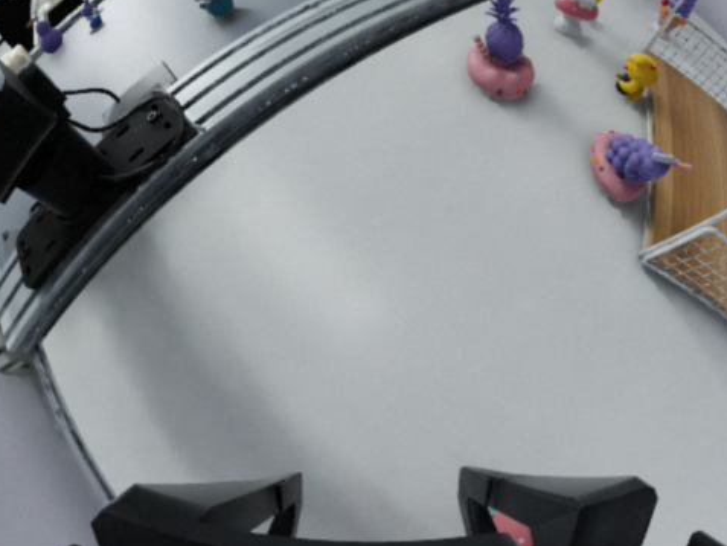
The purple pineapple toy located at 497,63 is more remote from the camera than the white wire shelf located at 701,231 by 103 mm.
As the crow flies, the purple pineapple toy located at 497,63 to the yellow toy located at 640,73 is 148 mm.
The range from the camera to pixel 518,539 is 131 mm.
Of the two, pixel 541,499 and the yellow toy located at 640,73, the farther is the yellow toy located at 640,73.
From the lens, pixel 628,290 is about 212 mm away.
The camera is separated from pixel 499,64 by 249 mm.
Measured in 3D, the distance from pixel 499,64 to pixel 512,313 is 206 mm.
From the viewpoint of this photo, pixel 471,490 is 94 mm away.
